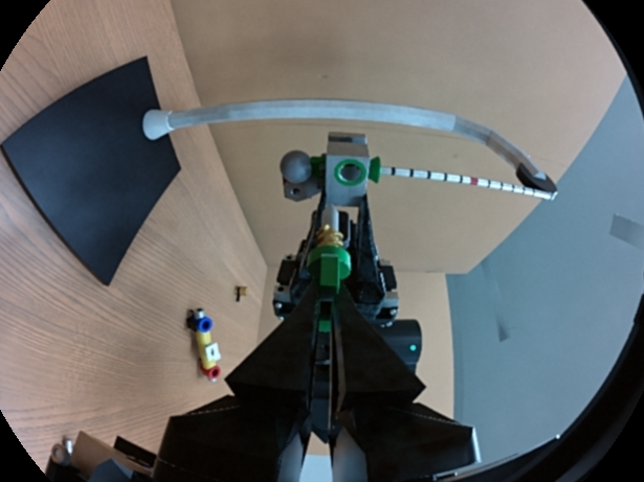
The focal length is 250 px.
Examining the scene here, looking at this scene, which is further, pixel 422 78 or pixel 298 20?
pixel 422 78

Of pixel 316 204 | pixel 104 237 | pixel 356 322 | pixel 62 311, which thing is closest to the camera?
pixel 356 322

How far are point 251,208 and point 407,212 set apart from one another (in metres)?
0.458

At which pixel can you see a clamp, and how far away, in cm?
[340,151], 14.3 cm

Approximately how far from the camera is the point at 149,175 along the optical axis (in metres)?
0.275

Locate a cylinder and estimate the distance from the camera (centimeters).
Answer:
[209, 357], 41.6 centimeters

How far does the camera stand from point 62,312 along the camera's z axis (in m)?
0.144

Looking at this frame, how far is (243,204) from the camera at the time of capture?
69.0 cm

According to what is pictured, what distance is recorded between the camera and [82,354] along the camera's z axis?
0.528ft

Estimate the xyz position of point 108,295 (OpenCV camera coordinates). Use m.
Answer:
(-0.262, 0.067, 0.219)

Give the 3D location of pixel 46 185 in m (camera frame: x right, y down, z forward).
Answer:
(-0.244, -0.049, 0.117)

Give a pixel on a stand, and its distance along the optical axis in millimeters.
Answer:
[98, 154], 179 millimeters

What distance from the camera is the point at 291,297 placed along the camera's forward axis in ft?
0.587

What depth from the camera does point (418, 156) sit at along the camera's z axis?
509 mm

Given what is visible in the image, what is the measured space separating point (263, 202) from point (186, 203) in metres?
0.288

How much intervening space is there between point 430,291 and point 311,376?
1.043 metres

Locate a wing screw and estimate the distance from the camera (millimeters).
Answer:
(330, 239), 106 millimeters

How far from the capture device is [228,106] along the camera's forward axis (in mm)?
247

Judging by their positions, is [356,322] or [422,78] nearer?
[356,322]

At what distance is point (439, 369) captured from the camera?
82.1 centimetres

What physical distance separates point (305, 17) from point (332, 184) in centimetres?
32.9
